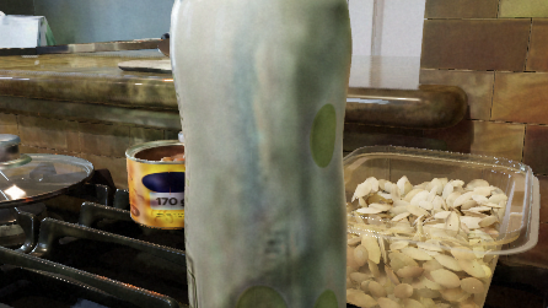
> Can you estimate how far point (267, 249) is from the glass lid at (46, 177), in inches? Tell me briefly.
Around 18.6 inches, point to point.
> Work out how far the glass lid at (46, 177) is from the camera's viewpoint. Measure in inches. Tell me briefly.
I'd estimate 21.7 inches.
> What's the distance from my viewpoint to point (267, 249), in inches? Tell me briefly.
Looks like 5.7 inches.
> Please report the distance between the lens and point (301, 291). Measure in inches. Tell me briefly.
It's roughly 5.9 inches from the lens.
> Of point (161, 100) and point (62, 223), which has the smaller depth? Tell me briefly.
That's point (62, 223).
